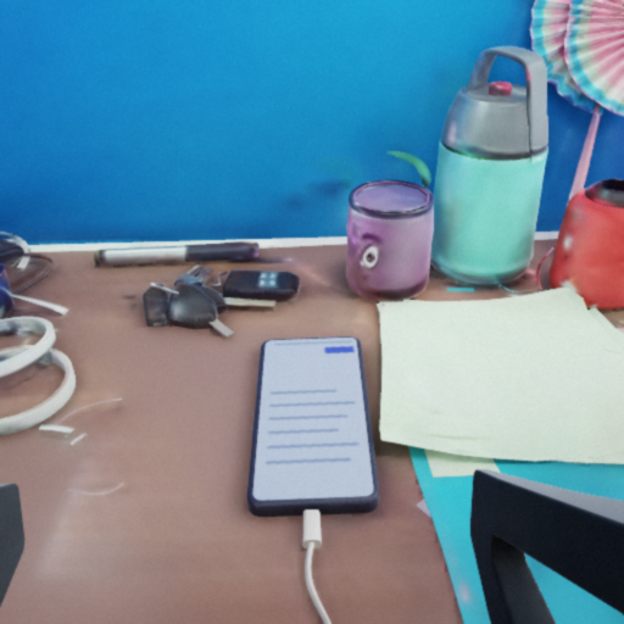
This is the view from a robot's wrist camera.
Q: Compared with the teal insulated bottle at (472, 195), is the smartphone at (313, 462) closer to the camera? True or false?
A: True
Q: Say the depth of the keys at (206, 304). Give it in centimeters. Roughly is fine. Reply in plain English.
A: Measured from the camera, the keys at (206, 304) is 54cm away.
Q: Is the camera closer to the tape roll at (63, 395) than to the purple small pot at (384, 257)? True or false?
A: True
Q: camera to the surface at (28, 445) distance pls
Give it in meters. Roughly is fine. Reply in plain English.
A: The surface at (28, 445) appears at a camera distance of 0.43m.
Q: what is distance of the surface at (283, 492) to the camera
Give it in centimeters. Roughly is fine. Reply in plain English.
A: Relative to the camera, the surface at (283, 492) sits at a depth of 38cm.
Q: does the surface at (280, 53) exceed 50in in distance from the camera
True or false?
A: False
